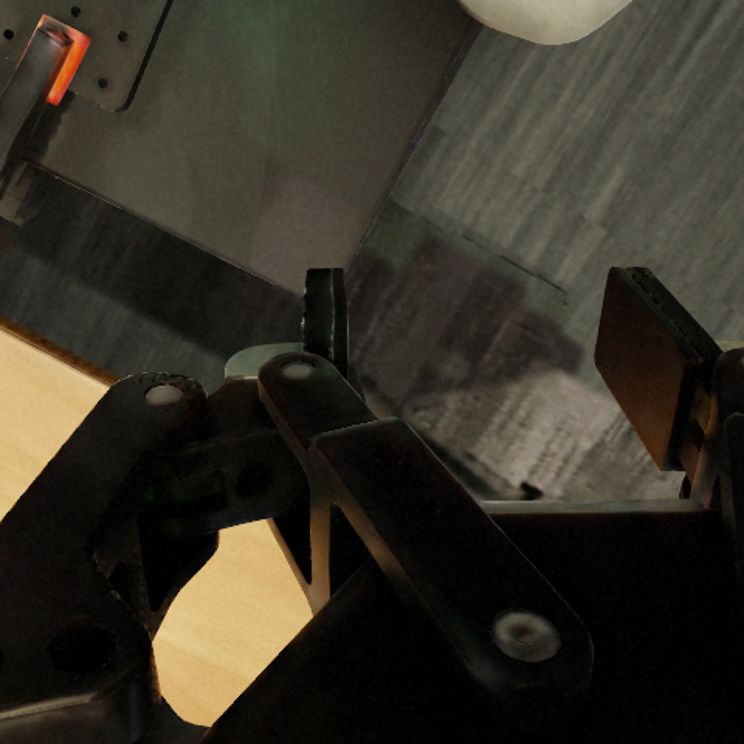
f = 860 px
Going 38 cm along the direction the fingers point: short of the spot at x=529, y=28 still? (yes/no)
No
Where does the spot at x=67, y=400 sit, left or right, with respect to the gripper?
left
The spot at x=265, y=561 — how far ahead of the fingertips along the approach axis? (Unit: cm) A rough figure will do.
29
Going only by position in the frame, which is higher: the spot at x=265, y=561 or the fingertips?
The fingertips
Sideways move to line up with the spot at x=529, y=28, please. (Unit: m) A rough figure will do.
right by 0.06
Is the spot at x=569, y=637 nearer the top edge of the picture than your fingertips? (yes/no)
No
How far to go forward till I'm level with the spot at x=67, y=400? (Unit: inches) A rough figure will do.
12
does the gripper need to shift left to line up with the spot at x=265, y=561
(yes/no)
Yes
